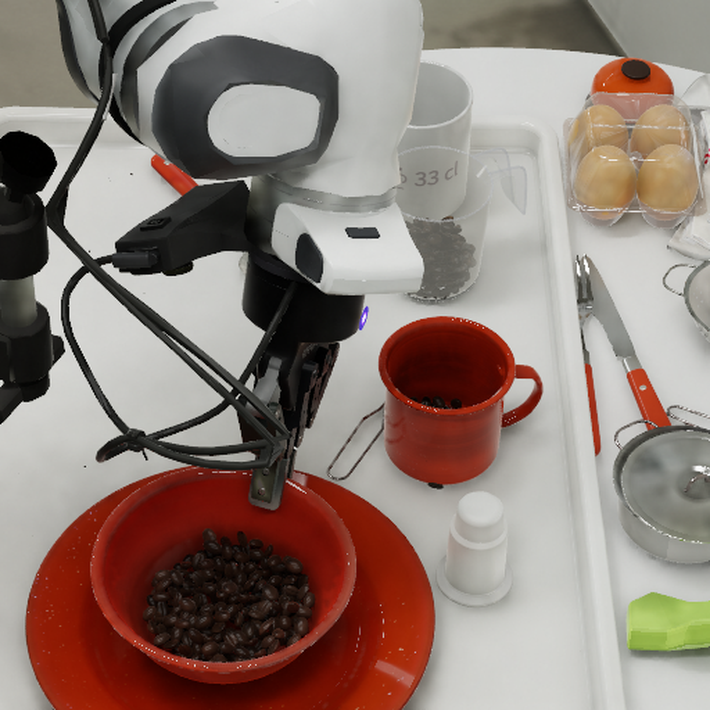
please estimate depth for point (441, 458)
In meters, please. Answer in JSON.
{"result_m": 1.59}
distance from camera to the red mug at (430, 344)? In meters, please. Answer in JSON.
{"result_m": 1.62}
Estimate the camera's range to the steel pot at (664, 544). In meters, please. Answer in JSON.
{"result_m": 1.56}
